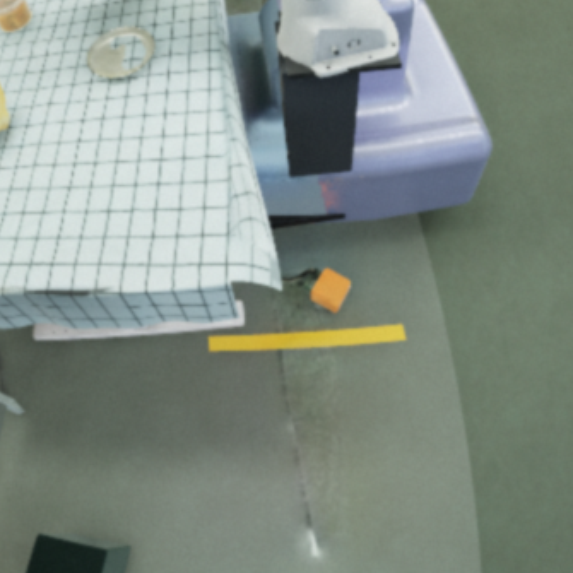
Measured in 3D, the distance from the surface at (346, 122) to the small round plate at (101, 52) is 50cm.
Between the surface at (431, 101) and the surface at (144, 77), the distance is 74cm.
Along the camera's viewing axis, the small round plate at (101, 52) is 97cm out.
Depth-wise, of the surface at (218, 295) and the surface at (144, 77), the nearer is the surface at (218, 295).
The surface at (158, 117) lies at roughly 90cm from the camera.
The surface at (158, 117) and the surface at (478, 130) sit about 78cm from each other.
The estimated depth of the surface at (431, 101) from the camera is 133cm.
